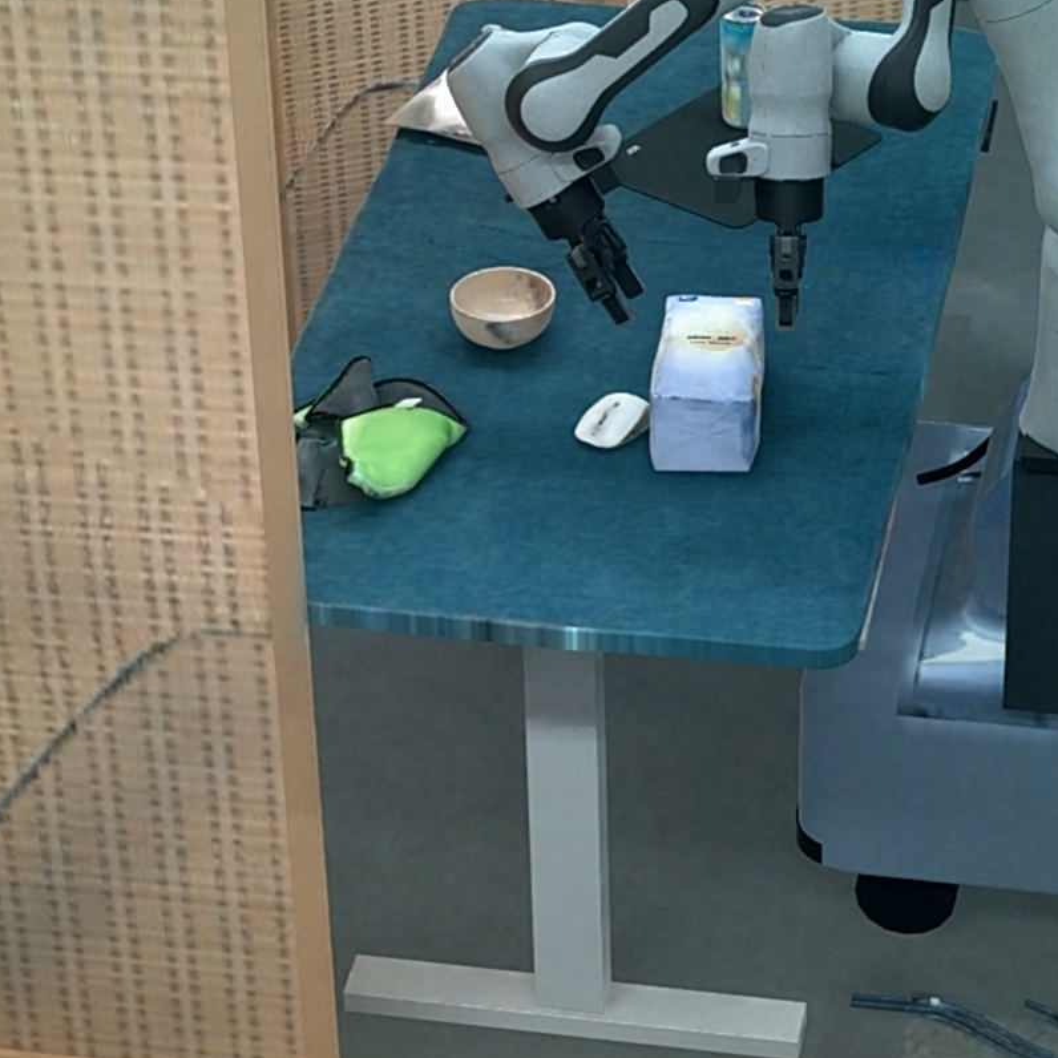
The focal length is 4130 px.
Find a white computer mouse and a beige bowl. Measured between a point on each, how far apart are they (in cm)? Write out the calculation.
White computer mouse: at (608, 422), depth ≈ 448.8 cm
Beige bowl: at (513, 295), depth ≈ 471.8 cm
Gap across the image ≈ 17.8 cm
Depth gap = 471.8 - 448.8 = 23.0 cm
Straight-line distance = √(gap across the image² + depth gap²) = √(17.8² + 23.0²) = 29.1 cm
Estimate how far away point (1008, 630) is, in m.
4.568
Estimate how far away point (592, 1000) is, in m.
4.749
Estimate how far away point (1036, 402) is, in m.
4.442
